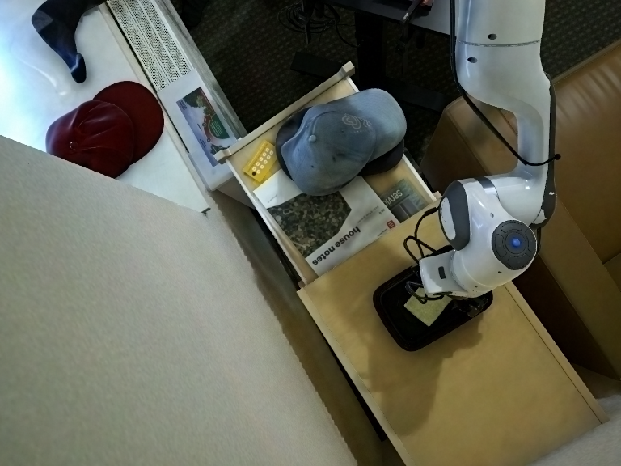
**Question:** I'd like the distance from the camera to the light blue cap at (318, 140). In millimeters, please. Answer in a sentence.
**Answer:** The camera is separated from the light blue cap at (318, 140) by 1030 millimetres.

**Question:** I'd like the distance from the camera to the dark cap at (288, 127). In millimeters, please. Answer in a sentence.
**Answer:** The camera is separated from the dark cap at (288, 127) by 1153 millimetres.

**Question:** I'd like the distance from the camera to the open drawer at (237, 160). In millimeters, please. Answer in a sentence.
**Answer:** The camera is separated from the open drawer at (237, 160) by 1185 millimetres.

**Question:** I'd like the distance from the camera to the dark sock at (57, 13). In millimeters, please. Answer in a sentence.
**Answer:** The camera is separated from the dark sock at (57, 13) by 1148 millimetres.

**Question:** I'd like the distance from the camera to pixel (123, 107). In millimeters, please. Answer in a sentence.
**Answer:** The camera is separated from pixel (123, 107) by 1131 millimetres.

**Question:** I'd like the distance from the camera to pixel (601, 139). In millimeters, please. Answer in a sentence.
**Answer:** The camera is separated from pixel (601, 139) by 1330 millimetres.

**Question:** How far back from the lens is pixel (453, 186)? In millimeters, please. Answer in a sentence.
**Answer:** Looking through the camera, pixel (453, 186) is about 802 millimetres away.

